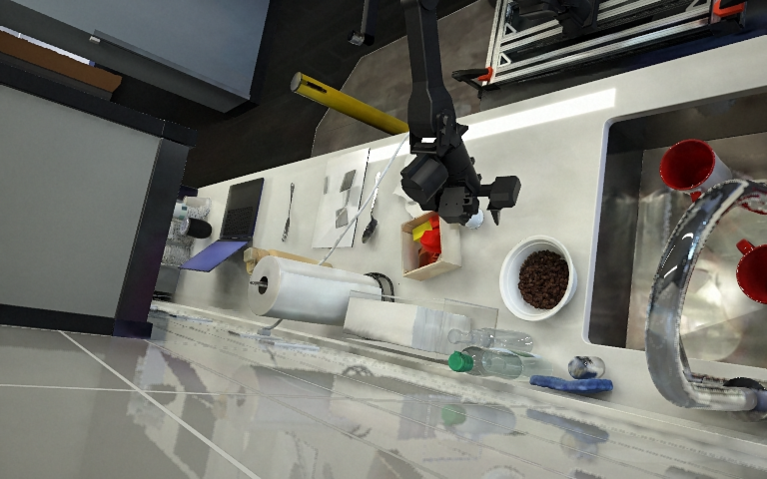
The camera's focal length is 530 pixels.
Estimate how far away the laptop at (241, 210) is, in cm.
202.1
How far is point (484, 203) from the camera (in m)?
1.156
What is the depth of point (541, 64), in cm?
112.5
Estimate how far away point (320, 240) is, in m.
1.642
